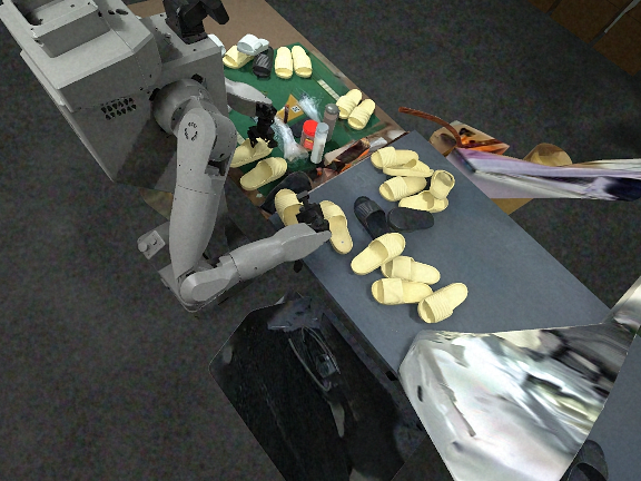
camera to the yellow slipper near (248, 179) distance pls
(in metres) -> 1.52 m
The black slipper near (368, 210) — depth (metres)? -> 1.36 m
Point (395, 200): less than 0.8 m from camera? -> no
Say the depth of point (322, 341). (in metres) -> 1.31 m
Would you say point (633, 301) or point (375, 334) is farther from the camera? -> point (633, 301)
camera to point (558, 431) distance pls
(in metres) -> 1.09 m
